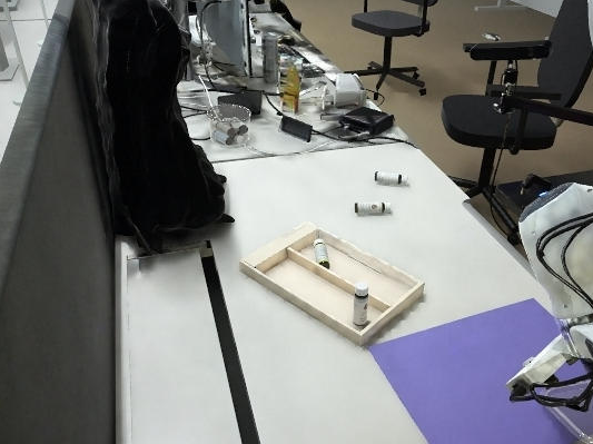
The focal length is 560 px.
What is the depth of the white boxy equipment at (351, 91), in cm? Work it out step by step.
True size ≈ 9.8 cm
Edge pixels: (334, 91), (367, 91)
Size in the image = 367 − 334 = 33 px
Distance = focal length × true size / size in the image = 560 × 9.8 / 33 = 166.3 cm
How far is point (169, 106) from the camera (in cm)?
94.4
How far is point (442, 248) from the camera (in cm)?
111.7
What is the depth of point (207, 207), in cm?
106.6
